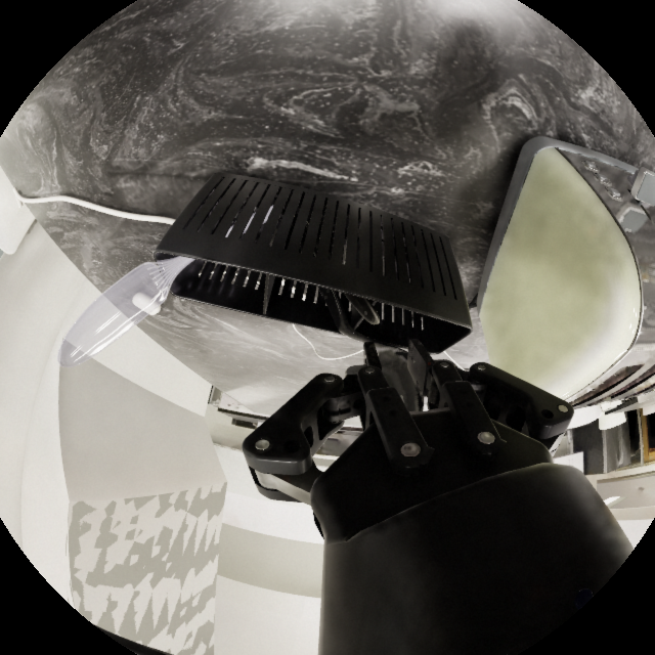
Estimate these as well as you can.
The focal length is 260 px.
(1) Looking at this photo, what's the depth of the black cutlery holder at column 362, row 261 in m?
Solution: Maybe 0.186 meters.
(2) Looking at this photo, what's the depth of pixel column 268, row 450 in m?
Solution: Maybe 0.077 meters.
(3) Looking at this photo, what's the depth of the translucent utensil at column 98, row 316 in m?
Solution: Maybe 0.139 meters.
